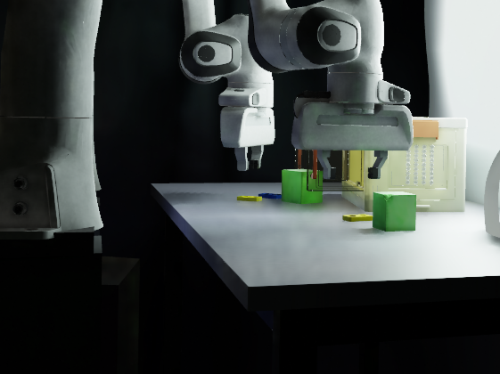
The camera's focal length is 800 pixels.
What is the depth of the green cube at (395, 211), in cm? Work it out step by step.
True size ~ 6.7 cm
Edges: (372, 211), (416, 211)
Size in pixels = 416 - 372 = 44 px
Distance = focal length * true size / size in pixels = 800 * 6.7 / 44 = 121.8 cm
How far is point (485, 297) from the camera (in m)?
0.86
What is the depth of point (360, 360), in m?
2.03
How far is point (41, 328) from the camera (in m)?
0.95
